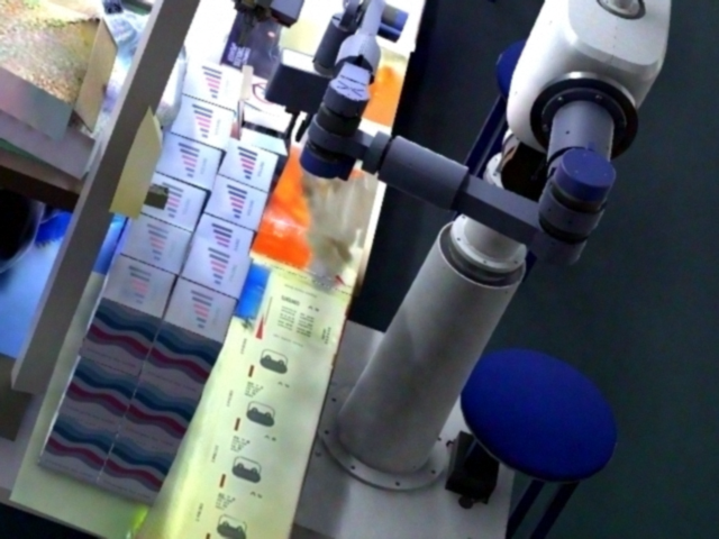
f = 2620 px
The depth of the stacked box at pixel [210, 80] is 405 cm.
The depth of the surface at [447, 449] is 485 cm.
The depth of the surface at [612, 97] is 399 cm.
